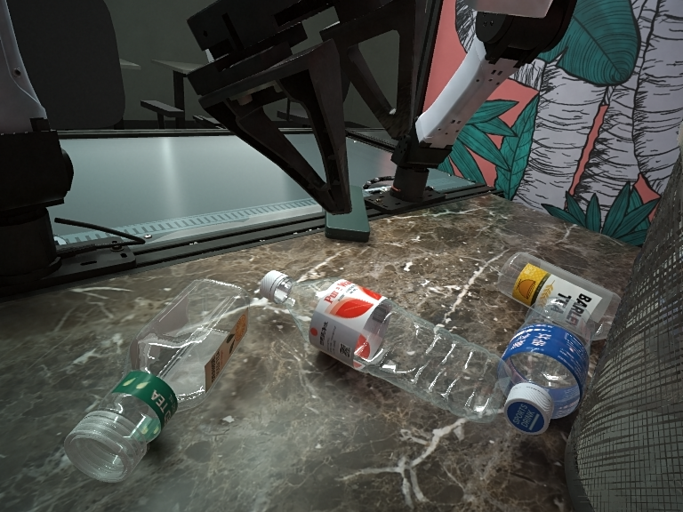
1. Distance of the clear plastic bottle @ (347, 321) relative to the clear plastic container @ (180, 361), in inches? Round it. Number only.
5
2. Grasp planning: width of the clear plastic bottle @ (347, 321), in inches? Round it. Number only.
2
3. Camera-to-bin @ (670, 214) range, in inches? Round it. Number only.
8
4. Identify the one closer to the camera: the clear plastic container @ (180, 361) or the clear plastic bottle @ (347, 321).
clear plastic container
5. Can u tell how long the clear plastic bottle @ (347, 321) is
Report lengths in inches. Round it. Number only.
8
